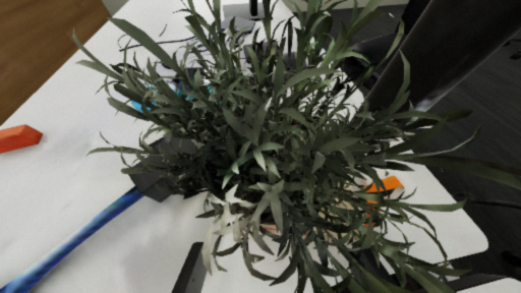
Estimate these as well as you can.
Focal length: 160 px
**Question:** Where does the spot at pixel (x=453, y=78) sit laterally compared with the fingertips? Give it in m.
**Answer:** right: 0.183m

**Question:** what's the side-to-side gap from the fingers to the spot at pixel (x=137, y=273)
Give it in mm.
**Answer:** left: 152mm

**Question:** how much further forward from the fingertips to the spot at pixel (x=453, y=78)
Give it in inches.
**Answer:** 3.6in

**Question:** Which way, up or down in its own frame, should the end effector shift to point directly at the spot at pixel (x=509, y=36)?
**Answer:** up

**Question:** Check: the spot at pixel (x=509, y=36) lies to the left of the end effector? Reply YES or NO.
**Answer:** NO

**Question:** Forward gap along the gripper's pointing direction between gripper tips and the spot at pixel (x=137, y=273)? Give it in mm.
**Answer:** 39mm

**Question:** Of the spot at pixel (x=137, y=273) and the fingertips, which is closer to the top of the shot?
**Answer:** the fingertips

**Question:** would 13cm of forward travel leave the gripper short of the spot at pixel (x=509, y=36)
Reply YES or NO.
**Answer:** NO

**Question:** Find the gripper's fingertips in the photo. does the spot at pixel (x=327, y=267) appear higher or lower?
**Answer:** lower

